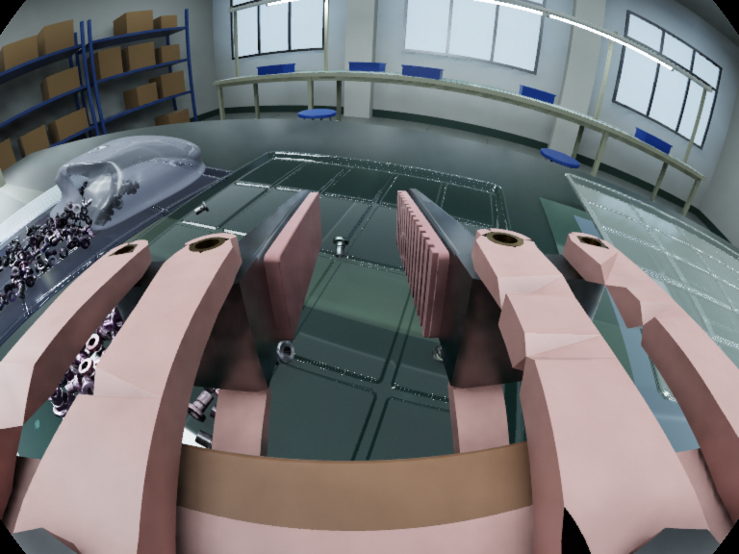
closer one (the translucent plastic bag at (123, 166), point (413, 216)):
point (413, 216)
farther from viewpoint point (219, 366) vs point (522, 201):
point (522, 201)
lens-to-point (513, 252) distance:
38 mm
